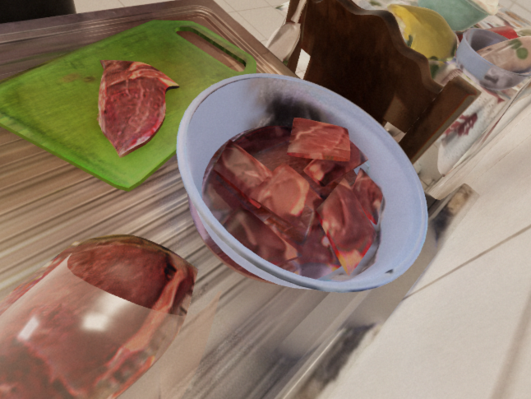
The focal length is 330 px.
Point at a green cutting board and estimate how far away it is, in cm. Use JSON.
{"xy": [45, 92], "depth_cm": 36.8}
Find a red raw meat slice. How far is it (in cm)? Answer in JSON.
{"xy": [125, 109], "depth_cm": 37.1}
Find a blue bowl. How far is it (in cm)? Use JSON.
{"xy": [491, 81], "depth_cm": 97.8}
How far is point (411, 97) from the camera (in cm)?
52.9
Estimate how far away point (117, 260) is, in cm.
26.3
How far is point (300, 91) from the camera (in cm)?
39.5
